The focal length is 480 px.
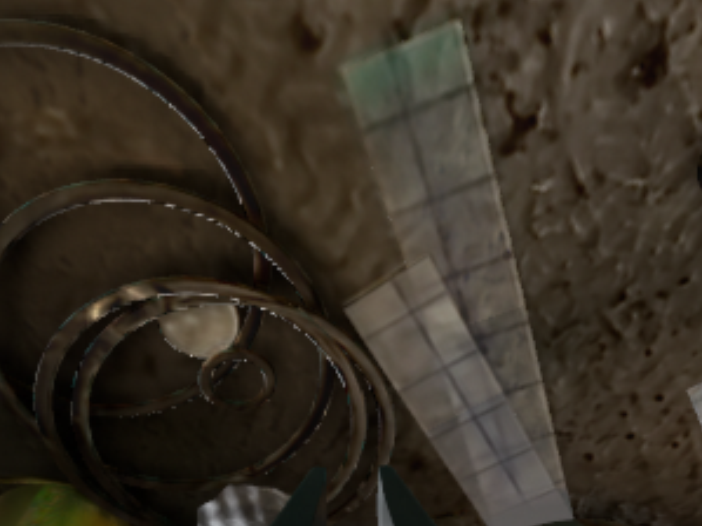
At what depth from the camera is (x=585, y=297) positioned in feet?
0.431

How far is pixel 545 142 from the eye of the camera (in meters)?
0.121

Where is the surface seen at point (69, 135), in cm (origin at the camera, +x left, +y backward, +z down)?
(6.4, -11.8, -2.6)

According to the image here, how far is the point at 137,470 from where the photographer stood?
0.143 metres

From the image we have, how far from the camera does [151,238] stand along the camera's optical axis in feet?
0.409

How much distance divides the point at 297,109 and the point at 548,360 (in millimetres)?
94

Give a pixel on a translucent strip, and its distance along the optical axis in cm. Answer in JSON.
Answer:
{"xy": [405, 329], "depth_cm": 13.0}

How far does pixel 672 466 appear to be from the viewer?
0.147m

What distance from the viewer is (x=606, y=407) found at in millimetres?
141

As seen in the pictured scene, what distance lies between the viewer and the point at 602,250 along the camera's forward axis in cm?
12.8

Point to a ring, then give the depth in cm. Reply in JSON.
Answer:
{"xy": [203, 282], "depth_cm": 11.8}

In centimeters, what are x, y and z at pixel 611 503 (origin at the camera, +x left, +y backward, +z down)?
(-8.9, -15.1, 8.4)

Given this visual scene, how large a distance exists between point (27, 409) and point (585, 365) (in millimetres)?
161

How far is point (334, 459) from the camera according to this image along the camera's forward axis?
5.65 inches
